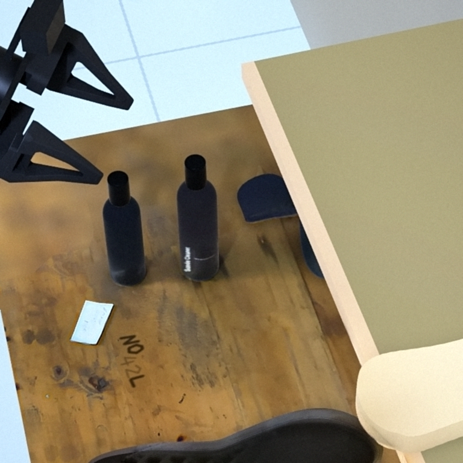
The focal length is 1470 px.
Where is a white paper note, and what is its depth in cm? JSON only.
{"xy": [100, 314], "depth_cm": 149.2}
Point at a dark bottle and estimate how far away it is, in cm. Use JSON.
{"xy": [193, 229], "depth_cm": 145.6}
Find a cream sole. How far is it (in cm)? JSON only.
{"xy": [400, 407], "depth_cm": 107.8}
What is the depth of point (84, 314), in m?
1.492
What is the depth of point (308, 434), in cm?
138.2
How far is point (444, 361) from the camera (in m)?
1.105
